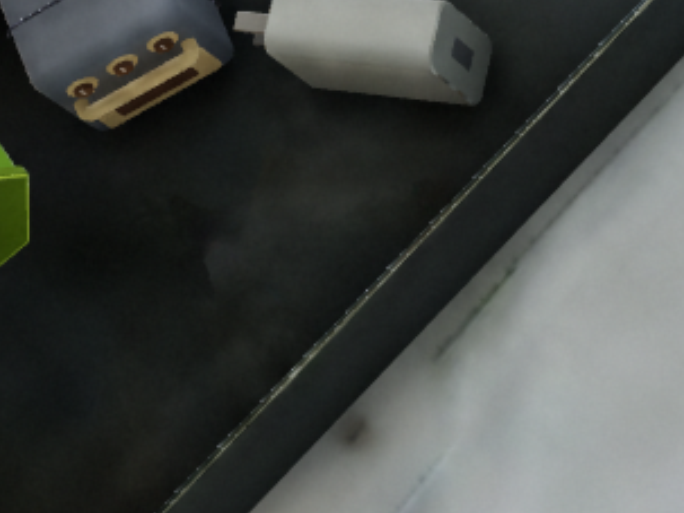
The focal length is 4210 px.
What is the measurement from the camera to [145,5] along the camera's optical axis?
103.5 cm

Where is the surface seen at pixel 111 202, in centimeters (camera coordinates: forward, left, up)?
(107.2, 5.9, 1.4)

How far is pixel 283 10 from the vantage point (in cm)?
102.7

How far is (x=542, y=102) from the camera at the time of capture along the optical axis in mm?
1034

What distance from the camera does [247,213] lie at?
3.467ft

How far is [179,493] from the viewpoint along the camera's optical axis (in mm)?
1007

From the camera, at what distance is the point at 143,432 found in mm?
1052

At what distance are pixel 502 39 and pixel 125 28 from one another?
93 mm

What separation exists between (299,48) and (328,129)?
0.036 metres

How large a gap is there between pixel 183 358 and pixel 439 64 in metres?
0.103

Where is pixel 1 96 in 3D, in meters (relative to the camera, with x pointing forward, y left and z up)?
(1.093, 0.089, 0.042)

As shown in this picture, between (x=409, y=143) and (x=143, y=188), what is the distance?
7.3cm

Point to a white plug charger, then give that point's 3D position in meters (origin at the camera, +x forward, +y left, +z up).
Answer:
[299, 39], at (1.023, 0.010, 0.053)

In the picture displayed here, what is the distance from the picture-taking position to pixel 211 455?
1.007 metres

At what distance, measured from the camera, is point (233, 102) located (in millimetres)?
1066
